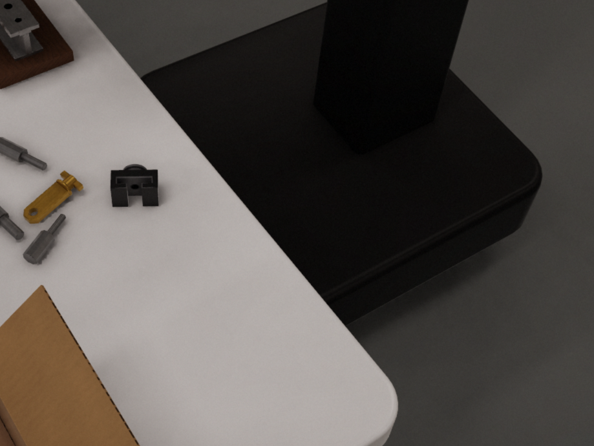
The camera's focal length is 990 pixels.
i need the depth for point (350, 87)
about 1650 mm

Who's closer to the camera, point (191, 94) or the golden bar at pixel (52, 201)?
the golden bar at pixel (52, 201)

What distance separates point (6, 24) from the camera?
about 1011 mm

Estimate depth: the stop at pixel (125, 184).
about 935 mm

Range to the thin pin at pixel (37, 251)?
about 905 mm

